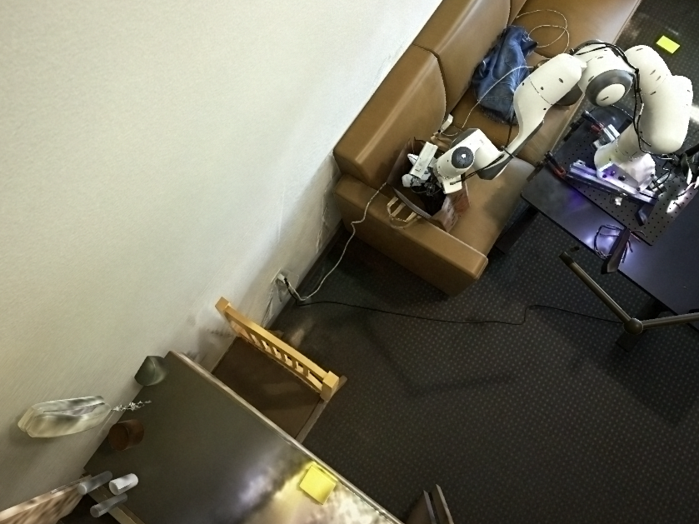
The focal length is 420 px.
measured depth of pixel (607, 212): 1.61 m
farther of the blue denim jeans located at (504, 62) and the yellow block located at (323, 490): the blue denim jeans
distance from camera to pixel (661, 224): 1.58 m
